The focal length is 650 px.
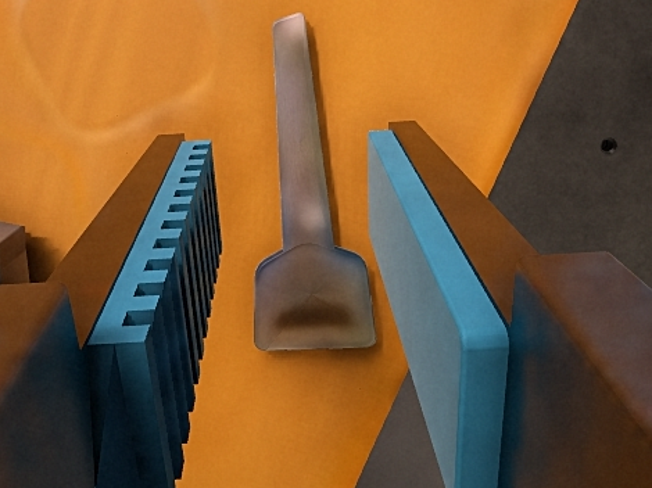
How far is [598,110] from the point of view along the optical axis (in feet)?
1.606

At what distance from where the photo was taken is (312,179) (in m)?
0.111

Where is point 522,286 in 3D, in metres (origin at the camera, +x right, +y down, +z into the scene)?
(0.012, 0.002, 0.040)

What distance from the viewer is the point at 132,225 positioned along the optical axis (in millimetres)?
59

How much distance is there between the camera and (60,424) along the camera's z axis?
0.038 metres

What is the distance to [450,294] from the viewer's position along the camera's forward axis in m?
0.048

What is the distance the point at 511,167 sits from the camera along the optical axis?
0.498 metres

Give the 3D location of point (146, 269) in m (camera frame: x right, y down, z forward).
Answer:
(-0.015, 0.002, 0.053)

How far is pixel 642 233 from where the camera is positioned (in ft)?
1.714

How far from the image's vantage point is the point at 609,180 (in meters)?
0.507

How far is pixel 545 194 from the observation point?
1.663 feet

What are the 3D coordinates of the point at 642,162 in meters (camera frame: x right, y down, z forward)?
(0.240, -0.065, 0.505)
